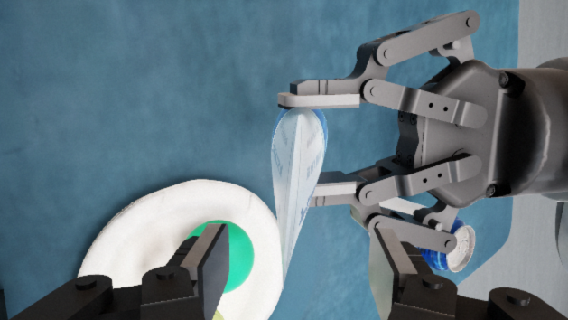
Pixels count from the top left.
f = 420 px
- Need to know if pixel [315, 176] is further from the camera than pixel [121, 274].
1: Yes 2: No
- 2
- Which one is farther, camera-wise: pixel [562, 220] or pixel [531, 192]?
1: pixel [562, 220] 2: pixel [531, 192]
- 1
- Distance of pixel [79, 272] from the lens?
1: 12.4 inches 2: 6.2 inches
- 1
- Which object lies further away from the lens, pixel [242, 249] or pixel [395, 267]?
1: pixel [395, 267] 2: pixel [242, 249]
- 2
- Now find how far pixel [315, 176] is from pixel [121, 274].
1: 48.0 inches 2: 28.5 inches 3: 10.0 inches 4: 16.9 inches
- 3
